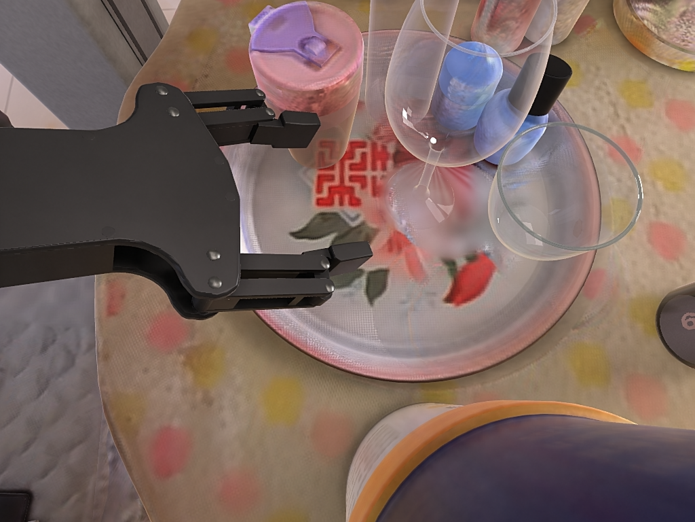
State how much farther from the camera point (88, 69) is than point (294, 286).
Point (88, 69) sits deeper in the scene than point (294, 286), by 384 millimeters.

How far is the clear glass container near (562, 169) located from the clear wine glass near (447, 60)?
The direct distance between the clear glass container near (562, 169) and the clear wine glass near (447, 60) works out to 201 millimeters.

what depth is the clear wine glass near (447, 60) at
The camera is separated from the clear wine glass near (447, 60) by 185 millimeters.

